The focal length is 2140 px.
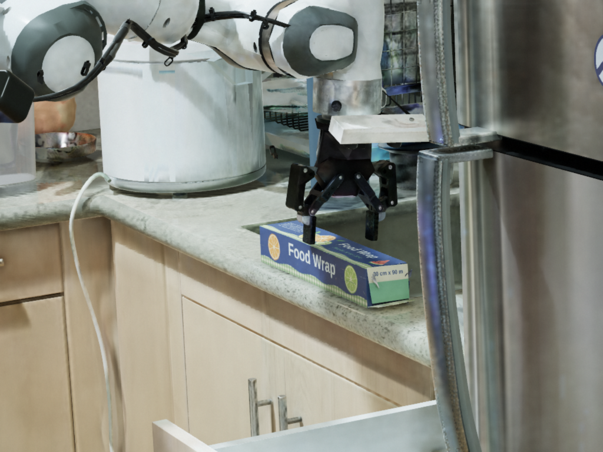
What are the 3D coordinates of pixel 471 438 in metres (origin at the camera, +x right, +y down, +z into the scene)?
(0.165, 0.205, 2.062)

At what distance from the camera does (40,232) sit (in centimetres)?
340.4

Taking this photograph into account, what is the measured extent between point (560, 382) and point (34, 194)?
5.342 ft

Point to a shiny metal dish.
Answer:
(85, 143)

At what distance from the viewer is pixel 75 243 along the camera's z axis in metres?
3.435

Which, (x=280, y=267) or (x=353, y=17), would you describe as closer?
(x=353, y=17)

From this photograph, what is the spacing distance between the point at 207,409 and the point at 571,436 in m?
1.287

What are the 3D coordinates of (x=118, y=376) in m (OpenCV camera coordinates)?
(-0.301, 0.248, 3.511)

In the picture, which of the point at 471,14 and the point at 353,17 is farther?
the point at 353,17

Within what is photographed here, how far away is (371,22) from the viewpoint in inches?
106.40

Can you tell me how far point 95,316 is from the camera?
11.309 ft

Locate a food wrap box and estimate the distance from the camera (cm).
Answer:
(380,284), 265.0 cm

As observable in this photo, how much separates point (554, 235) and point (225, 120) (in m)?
1.453

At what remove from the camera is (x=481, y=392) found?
6.939 feet

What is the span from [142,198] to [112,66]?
0.214m

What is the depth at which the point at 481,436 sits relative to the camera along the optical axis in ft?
6.974

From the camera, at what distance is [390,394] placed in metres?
2.659

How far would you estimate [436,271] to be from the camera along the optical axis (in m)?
2.017
